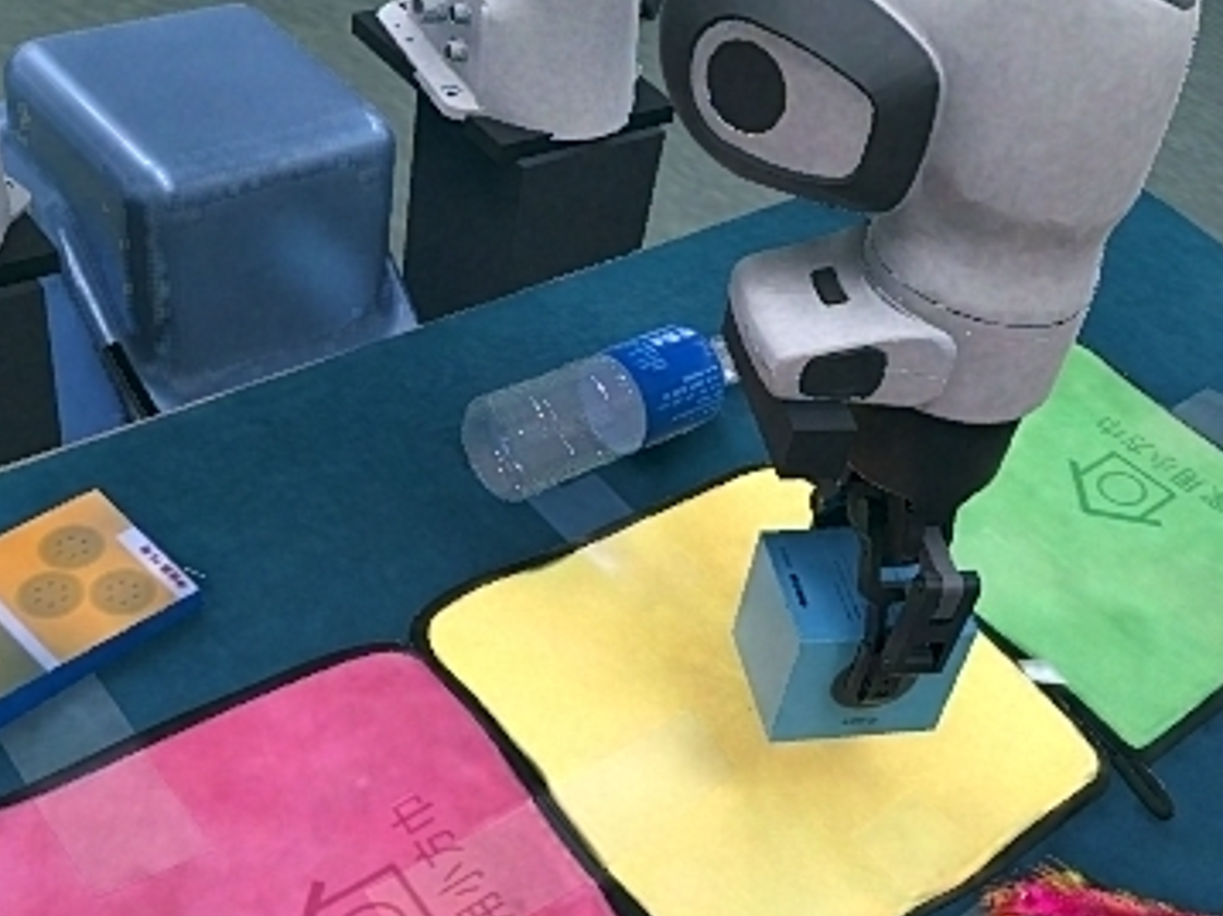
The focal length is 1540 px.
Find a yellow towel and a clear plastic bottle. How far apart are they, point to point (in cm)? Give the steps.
Yellow towel: pixel (835, 842), depth ≈ 77.1 cm
Clear plastic bottle: pixel (606, 425), depth ≈ 88.9 cm
Gap in the image plane ≈ 25.3 cm
Depth gap = 88.9 − 77.1 = 11.8 cm
Distance = √(gap in the image plane² + depth gap²) = √(25.3² + 11.8²) = 27.9 cm
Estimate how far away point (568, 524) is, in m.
0.896
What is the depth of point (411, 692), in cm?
77.5
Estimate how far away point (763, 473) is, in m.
0.954
